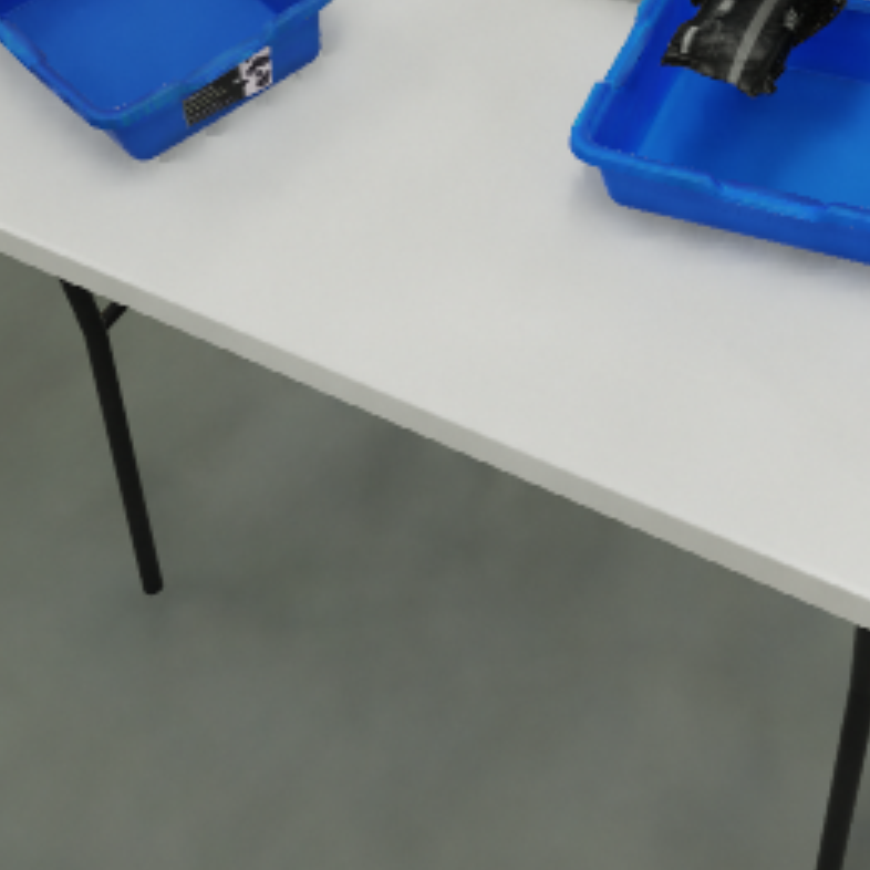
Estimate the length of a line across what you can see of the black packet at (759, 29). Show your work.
Actual span: about 7.2 cm
Endpoints: (704, 1), (793, 46)
Span in the image = sqrt((793 - 704)^2 + (46 - 1)^2) = 100 px
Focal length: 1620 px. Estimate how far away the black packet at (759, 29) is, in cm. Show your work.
Depth = focal length * actual span / span in the image = 1620 * 7.2 / 100 = 116.6 cm
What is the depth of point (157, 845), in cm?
173.7
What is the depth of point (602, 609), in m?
1.872
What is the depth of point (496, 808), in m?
1.725
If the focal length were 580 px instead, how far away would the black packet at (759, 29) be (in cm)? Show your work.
Depth = focal length * actual span / span in the image = 580 * 7.2 / 100 = 41.8 cm
